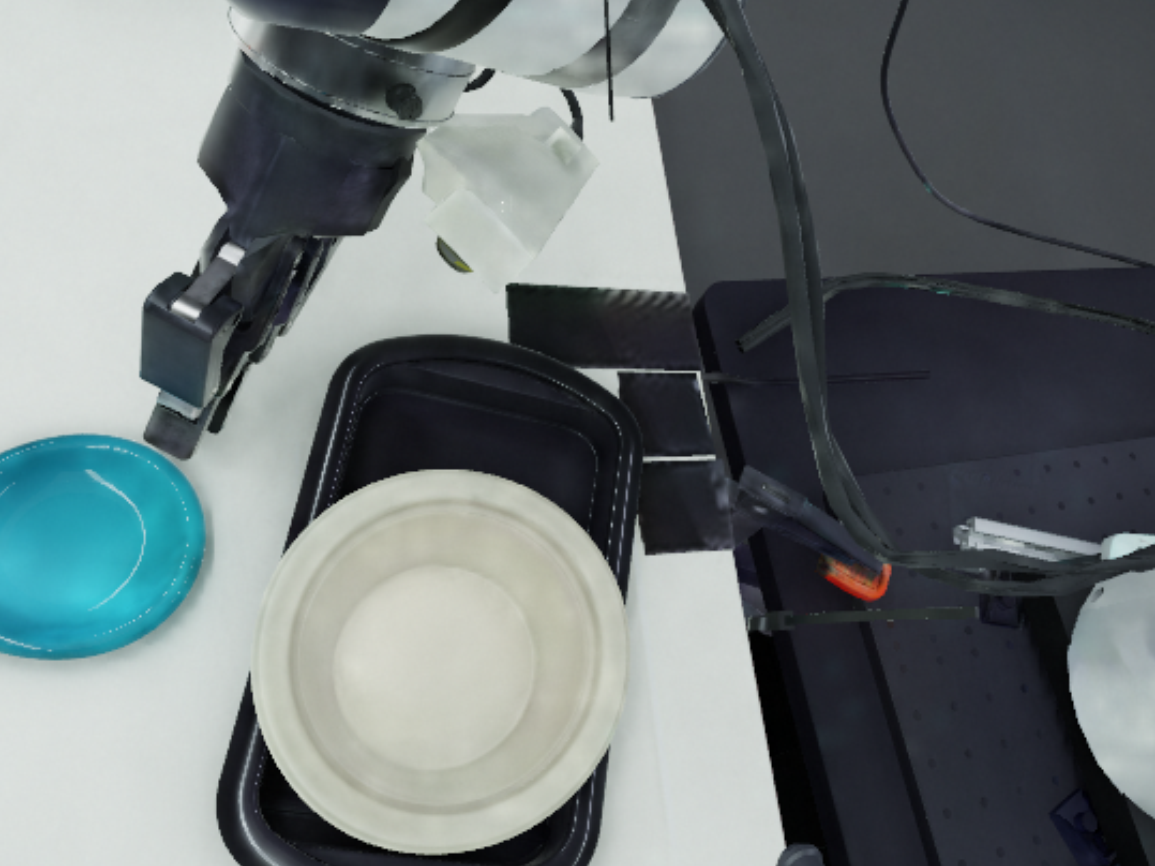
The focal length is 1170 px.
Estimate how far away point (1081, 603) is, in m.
0.664
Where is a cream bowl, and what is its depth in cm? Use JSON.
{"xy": [463, 667], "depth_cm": 52.8}
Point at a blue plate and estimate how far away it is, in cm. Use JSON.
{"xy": [121, 528], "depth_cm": 50.1}
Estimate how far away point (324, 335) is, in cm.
58.1
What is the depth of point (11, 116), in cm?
57.0
